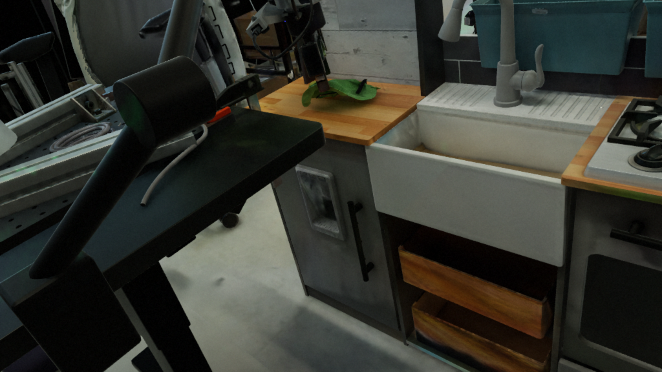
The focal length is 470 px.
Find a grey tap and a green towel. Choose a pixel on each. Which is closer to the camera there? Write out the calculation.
Grey tap: pixel (509, 46), depth ≈ 78.9 cm
Green towel: pixel (357, 92), depth ≈ 97.5 cm
Compare the depths: 78.9 < 97.5
Answer: grey tap
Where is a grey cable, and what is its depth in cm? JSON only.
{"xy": [150, 190], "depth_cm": 51.1}
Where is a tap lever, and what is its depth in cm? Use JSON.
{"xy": [538, 81], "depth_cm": 78.6}
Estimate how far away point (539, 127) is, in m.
0.79
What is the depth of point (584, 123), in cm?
73.4
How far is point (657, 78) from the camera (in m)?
0.74
